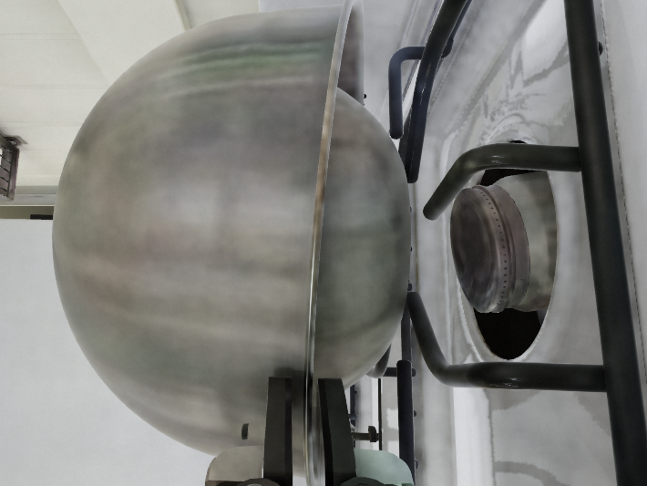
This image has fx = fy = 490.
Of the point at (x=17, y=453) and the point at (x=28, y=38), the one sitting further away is the point at (x=17, y=453).
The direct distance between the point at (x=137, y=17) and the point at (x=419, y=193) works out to 287 millimeters.
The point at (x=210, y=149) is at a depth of 139 millimeters.
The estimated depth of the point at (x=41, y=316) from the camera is 736 millimeters.
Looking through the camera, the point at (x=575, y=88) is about 134 millimeters away.
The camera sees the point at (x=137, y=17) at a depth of 422 millimeters.
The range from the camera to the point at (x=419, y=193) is 357 millimeters.
